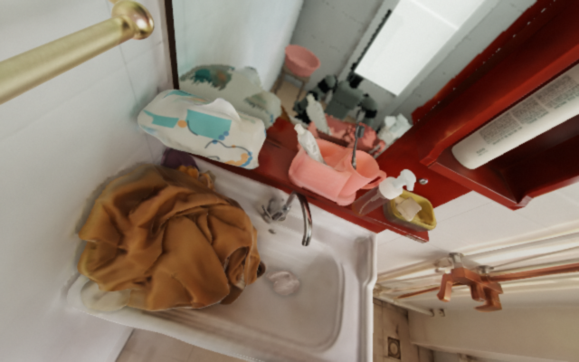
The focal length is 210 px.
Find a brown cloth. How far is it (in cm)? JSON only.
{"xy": [168, 234], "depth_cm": 47.2}
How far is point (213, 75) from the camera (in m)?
0.46
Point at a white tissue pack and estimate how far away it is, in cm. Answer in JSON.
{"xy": [207, 136], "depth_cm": 44.2}
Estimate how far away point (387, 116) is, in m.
0.43
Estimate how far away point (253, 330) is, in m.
0.57
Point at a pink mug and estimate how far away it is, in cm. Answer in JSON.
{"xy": [365, 172], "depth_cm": 52.6}
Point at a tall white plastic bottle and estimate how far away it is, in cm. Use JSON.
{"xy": [531, 116], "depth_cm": 32.6}
